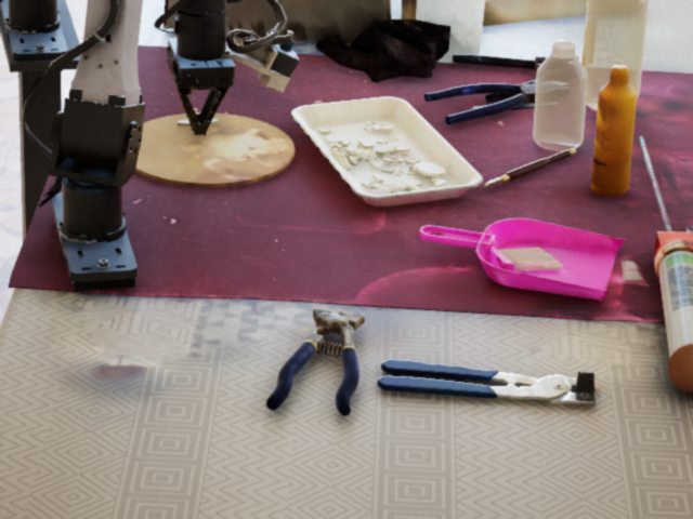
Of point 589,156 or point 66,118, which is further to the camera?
point 589,156

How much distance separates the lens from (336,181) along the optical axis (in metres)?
2.633

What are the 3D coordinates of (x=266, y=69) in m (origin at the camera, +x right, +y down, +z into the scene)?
(-0.093, -0.222, 2.684)

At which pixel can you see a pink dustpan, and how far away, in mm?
(583, 278), 2428 mm

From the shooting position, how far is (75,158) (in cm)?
240.6

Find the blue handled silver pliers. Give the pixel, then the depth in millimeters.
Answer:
(586, 385), 2201 millimeters

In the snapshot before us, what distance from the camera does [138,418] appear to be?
214.0 centimetres

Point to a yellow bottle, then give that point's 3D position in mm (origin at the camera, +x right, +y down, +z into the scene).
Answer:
(607,164), at (296, -107, 2602)

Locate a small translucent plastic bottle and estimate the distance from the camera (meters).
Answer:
(565, 82), 2.689 meters

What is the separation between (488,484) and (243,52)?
774mm

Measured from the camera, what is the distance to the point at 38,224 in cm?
250.2

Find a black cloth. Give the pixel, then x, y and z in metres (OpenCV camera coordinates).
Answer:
[376, 55], at (0.038, -0.261, 2.942)

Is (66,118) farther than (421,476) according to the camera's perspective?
Yes

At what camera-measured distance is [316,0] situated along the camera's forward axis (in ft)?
9.867

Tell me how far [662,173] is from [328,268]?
0.477 meters

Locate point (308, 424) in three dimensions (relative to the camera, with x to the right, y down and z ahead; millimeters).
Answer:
(-36, 154, 2142)

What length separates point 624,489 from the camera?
2.060 m

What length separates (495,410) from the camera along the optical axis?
2.179m

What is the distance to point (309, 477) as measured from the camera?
2059mm

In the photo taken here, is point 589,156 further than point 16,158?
No

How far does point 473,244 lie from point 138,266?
35.6 cm

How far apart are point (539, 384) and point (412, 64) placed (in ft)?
2.648
